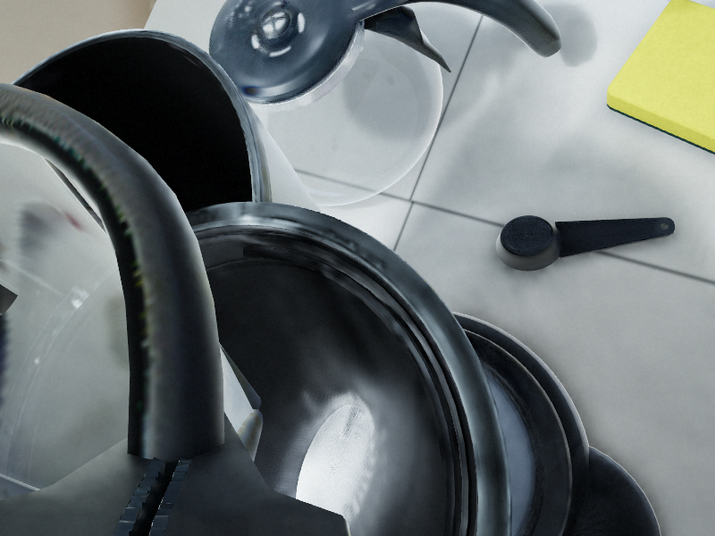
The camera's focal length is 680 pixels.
the black utensil at pixel (x=525, y=231) from gripper fingertips	0.371 m.
